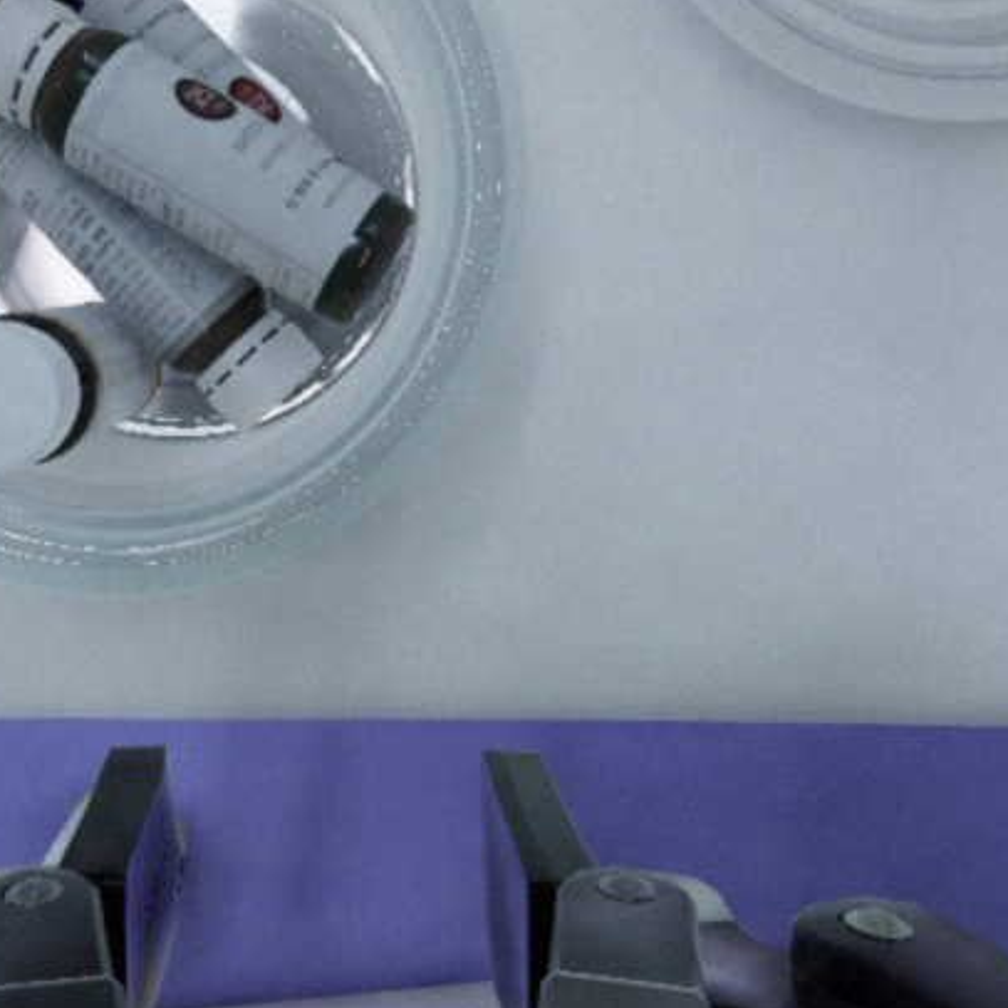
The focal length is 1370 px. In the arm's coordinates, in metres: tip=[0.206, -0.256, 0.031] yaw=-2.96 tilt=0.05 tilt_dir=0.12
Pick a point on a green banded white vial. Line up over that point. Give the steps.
Green banded white vial: pixel (323, 234)
Going straight down, the gripper lands at: (359, 600)
Offset right in the image ≈ -0.005 m
Offset up in the image ≈ 0.072 m
Image right, in the arm's axes = (cos(yaw), sin(yaw)) = (cos(-2.96), sin(-2.96)) = (-0.984, -0.181)
Image up, in the arm's axes = (-sin(yaw), cos(yaw)) = (0.181, -0.984)
Move = offset right × image right + offset up × image up = -0.005 × (-0.984, -0.181) + 0.072 × (0.181, -0.984) = (0.018, -0.070) m
New position = tip + move = (0.206, -0.256) + (0.018, -0.070) = (0.224, -0.326) m
Length of the move = √(0.018² + (-0.070)²) = 0.072 m
Lined up before the move (within 0.02 m)? 0.072 ≥ 0.02, so no
